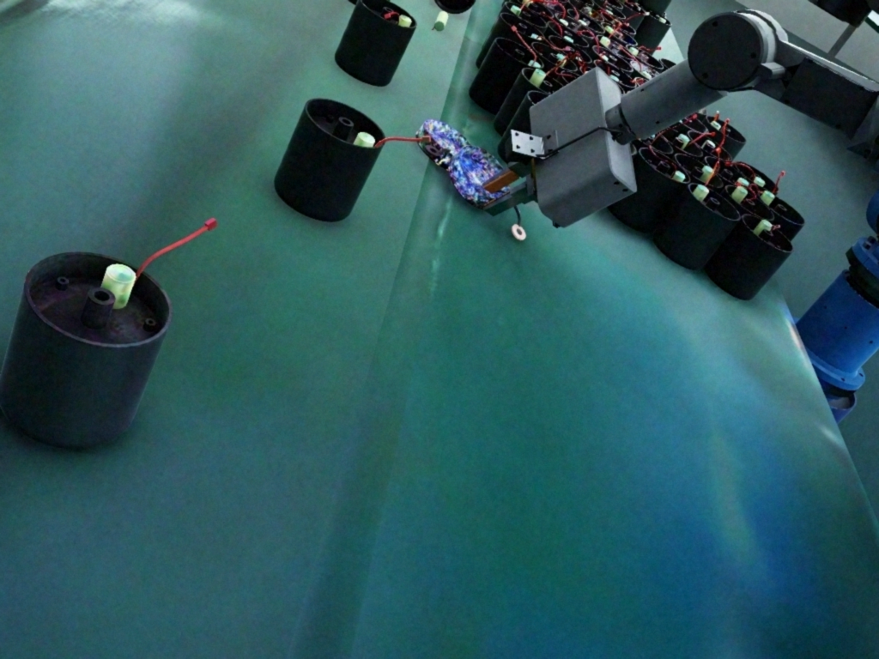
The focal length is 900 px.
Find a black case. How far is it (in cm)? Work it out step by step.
Pixel: (755, 244)
Endpoints: (724, 290), (774, 224)
Size in pixels = sqrt((774 - 724)^2 + (290 - 224)^2) = 83 px
True size: about 9.8 cm
Distance = focal length * true size / size in pixels = 900 * 9.8 / 83 = 106.3 cm
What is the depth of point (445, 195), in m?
0.97
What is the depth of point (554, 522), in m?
0.64
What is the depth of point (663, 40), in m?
2.16
